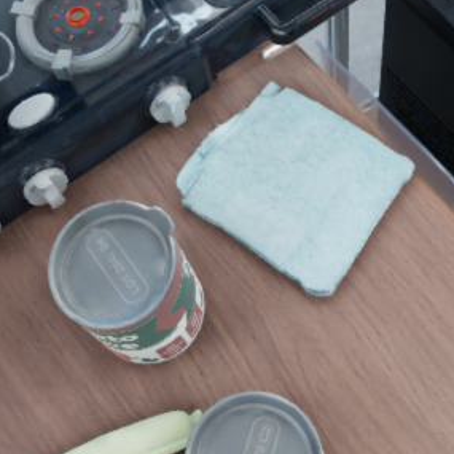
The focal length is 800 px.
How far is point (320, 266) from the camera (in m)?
0.46
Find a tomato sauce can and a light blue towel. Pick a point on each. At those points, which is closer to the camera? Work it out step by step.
Tomato sauce can: at (112, 246), depth ≈ 40.6 cm
Light blue towel: at (293, 187), depth ≈ 48.7 cm
Depths: 40.6 < 48.7
Answer: tomato sauce can
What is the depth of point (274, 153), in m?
0.50
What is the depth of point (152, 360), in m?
0.45
